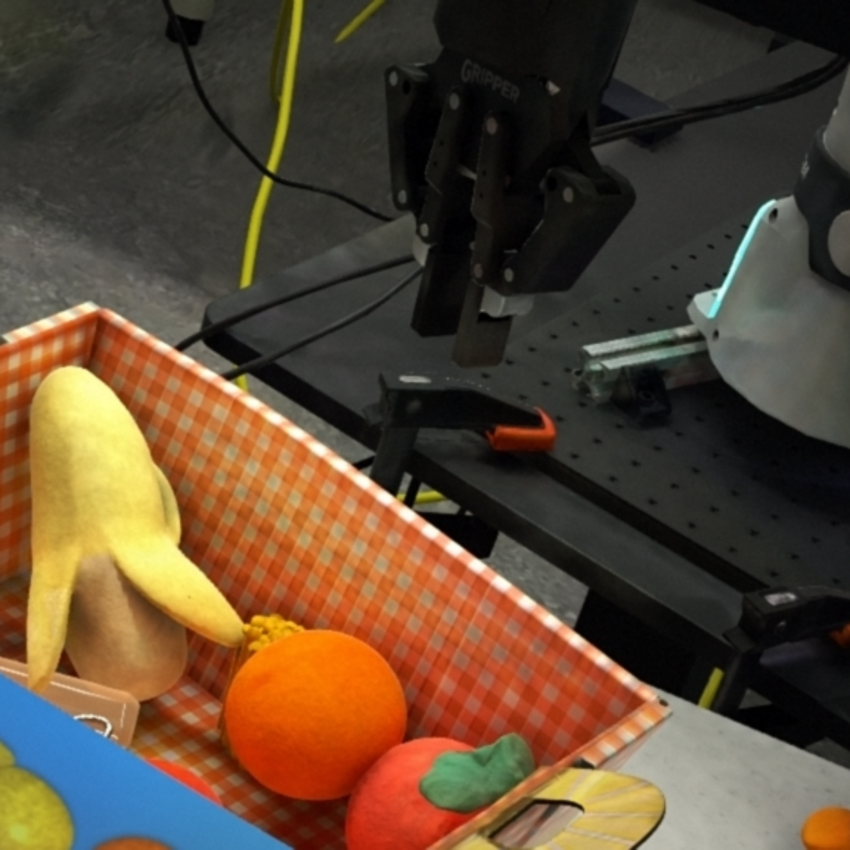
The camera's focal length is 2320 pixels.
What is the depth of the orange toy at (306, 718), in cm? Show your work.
Real span ≈ 5.8 cm
Edges: (251, 774), (375, 650)
Span in the image = √((375 - 251)² + (774 - 650)²) = 175 px
Distance = focal length · real span / span in the image = 2320 · 5.8 / 175 = 76.9 cm
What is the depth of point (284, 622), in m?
0.808
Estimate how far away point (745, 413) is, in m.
1.359
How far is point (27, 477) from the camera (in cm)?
85.4
